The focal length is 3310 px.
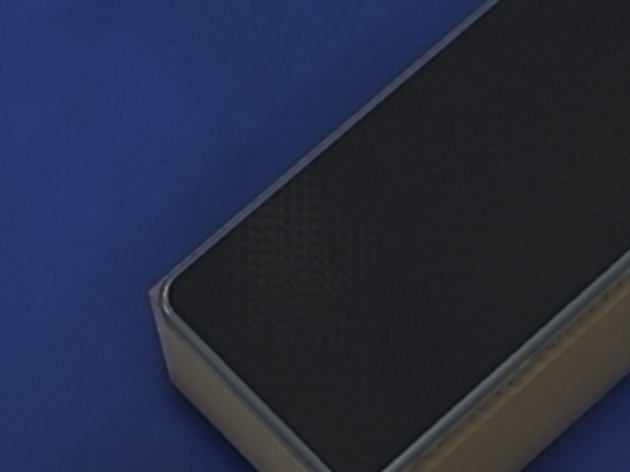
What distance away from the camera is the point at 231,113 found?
2.952 ft

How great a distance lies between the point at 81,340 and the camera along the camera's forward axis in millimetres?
876

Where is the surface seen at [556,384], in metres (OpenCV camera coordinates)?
(0.060, 0.037, 0.818)

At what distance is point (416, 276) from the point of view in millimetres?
801

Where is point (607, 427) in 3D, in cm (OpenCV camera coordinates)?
(7.6, 5.0, 85.9)

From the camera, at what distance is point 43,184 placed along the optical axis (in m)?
0.894

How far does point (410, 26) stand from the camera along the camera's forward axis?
2.977 ft

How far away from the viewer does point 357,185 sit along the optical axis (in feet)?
2.660

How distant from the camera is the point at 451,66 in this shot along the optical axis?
0.822 meters

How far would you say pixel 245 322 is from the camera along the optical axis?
0.798m

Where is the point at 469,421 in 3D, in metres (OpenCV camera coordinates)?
(0.037, 0.045, 0.795)

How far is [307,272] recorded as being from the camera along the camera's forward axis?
80.3 cm
